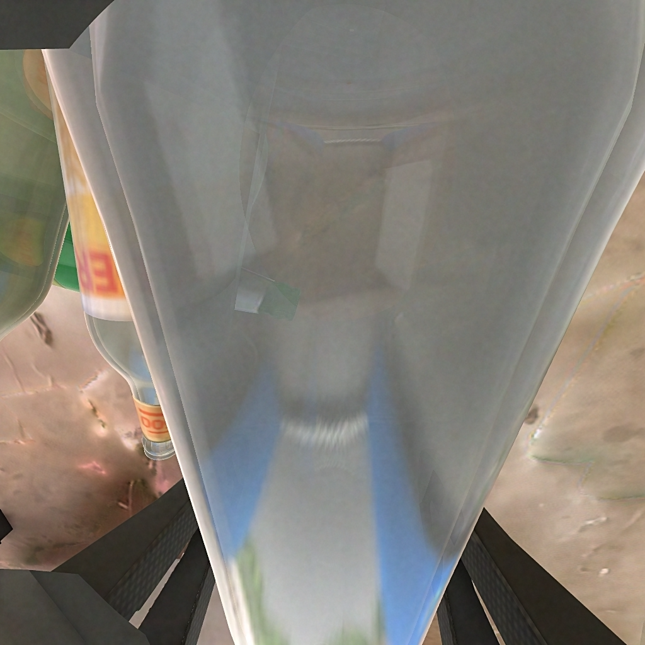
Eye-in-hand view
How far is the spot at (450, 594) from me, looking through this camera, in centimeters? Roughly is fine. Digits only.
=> 7
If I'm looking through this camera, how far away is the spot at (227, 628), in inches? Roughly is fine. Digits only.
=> 11
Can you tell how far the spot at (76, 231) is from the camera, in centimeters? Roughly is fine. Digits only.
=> 10
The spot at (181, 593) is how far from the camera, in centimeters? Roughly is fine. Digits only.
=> 7
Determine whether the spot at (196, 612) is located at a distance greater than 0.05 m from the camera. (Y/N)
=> Y
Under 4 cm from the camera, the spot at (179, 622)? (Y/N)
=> N
